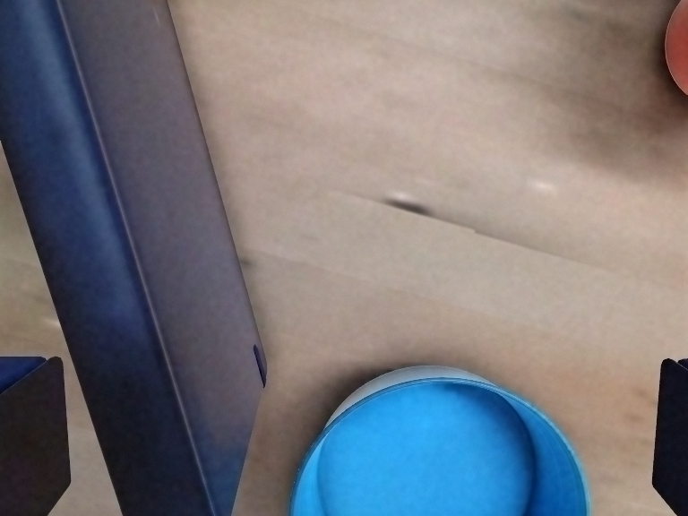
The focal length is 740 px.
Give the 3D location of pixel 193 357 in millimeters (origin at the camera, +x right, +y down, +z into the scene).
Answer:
(-41, 27, 201)

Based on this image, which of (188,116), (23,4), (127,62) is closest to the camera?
(23,4)

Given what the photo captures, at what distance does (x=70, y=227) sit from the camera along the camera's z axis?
0.16m

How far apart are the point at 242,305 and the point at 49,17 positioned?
0.16 meters

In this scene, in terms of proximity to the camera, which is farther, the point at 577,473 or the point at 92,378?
the point at 577,473

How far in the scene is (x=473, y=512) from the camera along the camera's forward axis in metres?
0.33

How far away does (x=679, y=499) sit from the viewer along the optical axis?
9.3 centimetres

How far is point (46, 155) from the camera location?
0.16 metres

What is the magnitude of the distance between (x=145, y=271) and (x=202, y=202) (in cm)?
9.1

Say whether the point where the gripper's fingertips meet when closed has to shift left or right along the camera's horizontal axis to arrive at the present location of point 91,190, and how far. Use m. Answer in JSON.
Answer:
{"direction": "left", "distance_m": 0.058}

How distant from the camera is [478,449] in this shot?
0.33 meters

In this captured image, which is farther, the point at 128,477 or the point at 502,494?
the point at 502,494

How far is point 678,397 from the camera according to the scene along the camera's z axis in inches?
3.68

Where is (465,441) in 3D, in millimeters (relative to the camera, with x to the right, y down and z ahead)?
(53, 81, 325)

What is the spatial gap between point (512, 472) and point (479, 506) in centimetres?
2.2

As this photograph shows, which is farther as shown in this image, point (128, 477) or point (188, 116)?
point (188, 116)

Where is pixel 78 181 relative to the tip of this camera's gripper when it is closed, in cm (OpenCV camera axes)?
(-6.1, -3.9, 6.2)

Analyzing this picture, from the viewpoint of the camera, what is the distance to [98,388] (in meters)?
0.17

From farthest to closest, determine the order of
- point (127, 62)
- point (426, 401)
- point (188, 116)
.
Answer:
point (426, 401)
point (188, 116)
point (127, 62)

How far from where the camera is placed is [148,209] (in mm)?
193

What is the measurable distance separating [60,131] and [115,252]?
0.094 feet

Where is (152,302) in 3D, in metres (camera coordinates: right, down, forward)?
(-0.046, 0.011, 0.178)

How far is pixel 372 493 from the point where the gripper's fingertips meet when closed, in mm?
242

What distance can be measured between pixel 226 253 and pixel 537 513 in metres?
0.18

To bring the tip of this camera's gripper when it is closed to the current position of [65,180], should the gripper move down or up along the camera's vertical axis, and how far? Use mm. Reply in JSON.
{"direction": "up", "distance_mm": 39}

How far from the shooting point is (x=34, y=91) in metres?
0.16

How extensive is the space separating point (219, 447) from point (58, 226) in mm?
77
